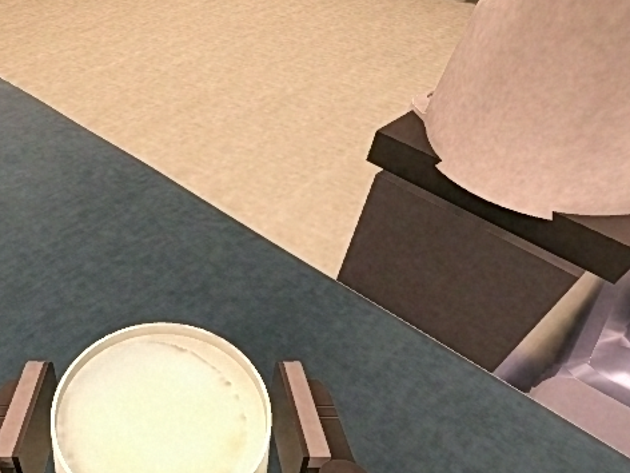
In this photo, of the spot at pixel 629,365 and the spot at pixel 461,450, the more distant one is the spot at pixel 629,365.
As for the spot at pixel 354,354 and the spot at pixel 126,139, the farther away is the spot at pixel 126,139.
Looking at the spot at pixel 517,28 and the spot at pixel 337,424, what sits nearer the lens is the spot at pixel 337,424.
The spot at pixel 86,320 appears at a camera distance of 22.6cm.
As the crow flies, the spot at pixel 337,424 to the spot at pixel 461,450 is 11.9cm.
